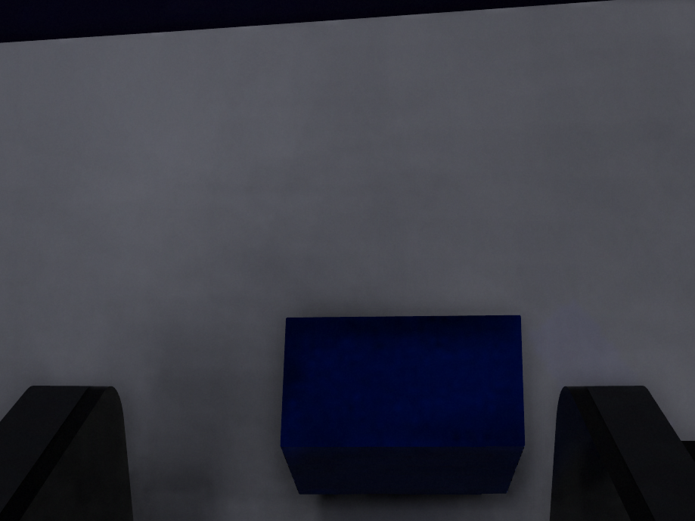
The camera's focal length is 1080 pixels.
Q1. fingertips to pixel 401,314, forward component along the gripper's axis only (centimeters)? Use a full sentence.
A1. The axial distance from the jaws to pixel 401,314 is 3.5 cm.

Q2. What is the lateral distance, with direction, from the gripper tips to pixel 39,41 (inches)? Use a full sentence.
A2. Seen from the wrist camera, pixel 39,41 is offset from the fingertips by 1.6 in to the left.

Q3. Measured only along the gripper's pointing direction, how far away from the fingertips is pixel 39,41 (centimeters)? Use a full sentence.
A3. The approach-axis offset between the TCP and pixel 39,41 is 6.0 cm.

